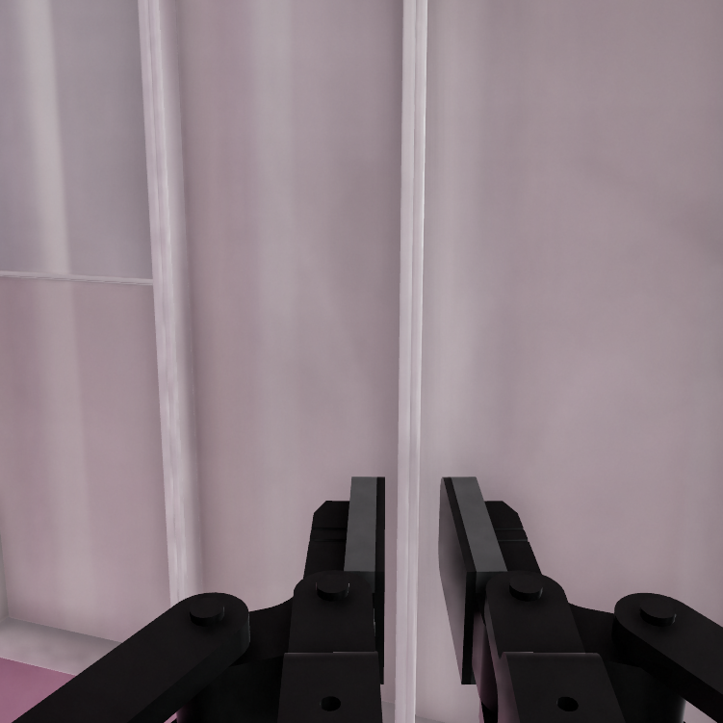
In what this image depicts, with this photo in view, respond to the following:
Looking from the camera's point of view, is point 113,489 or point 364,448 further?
point 113,489

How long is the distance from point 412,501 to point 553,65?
9.2cm

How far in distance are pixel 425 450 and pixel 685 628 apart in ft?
0.247

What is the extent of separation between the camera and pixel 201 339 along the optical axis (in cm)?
20.4

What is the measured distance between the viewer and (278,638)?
12.8 cm

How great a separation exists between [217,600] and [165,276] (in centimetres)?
8.8

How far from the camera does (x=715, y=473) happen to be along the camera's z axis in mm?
167

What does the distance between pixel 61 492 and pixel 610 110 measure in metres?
0.167

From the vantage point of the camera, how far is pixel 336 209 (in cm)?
18.5

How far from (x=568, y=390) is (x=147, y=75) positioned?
110 mm

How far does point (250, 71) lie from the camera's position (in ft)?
0.608

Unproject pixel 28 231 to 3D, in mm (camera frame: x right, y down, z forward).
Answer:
(-84, -33, 215)

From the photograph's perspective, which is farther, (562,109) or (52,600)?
(52,600)

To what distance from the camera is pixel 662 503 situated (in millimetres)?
172

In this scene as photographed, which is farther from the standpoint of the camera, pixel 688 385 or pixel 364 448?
pixel 364 448

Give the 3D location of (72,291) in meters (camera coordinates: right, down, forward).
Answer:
(-0.072, -0.018, 0.214)

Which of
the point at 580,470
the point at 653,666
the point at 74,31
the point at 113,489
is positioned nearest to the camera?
the point at 653,666

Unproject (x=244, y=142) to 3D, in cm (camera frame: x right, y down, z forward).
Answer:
(-2.6, -4.8, 18.9)

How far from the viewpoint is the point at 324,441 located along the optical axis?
0.651ft

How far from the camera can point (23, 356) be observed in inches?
8.82

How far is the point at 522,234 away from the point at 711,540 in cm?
7.2

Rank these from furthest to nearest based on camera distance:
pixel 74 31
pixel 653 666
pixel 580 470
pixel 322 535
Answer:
pixel 74 31, pixel 580 470, pixel 322 535, pixel 653 666

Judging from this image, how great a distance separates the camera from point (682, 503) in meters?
0.171
